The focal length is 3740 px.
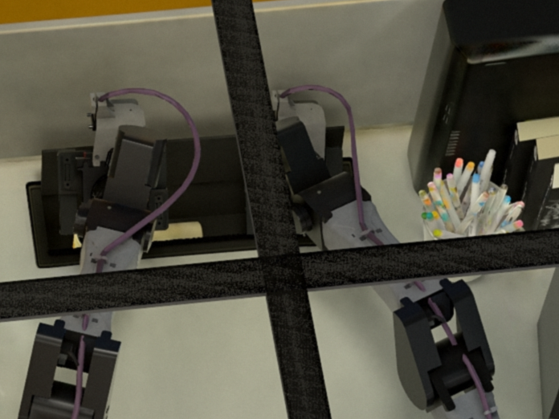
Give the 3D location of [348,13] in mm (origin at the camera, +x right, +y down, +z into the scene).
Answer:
(80, -227, 4340)

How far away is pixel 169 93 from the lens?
14.536 ft

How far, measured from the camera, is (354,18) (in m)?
4.353

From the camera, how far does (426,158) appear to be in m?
4.467

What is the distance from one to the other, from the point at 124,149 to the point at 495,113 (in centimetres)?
46.2

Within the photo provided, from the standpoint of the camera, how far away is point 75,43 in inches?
169.29

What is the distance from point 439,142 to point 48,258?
1.592ft

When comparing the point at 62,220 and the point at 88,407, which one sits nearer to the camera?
the point at 88,407

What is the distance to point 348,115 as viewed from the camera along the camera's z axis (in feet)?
14.398

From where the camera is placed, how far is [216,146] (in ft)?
14.708

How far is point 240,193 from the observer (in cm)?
455.9

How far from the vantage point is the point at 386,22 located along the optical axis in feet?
14.339

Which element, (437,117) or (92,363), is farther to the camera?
(437,117)

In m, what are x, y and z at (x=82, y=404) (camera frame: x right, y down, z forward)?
(-0.210, 0.209, 3.988)

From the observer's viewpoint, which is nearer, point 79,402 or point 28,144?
point 79,402

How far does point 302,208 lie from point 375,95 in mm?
277

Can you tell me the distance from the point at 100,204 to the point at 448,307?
0.405 meters
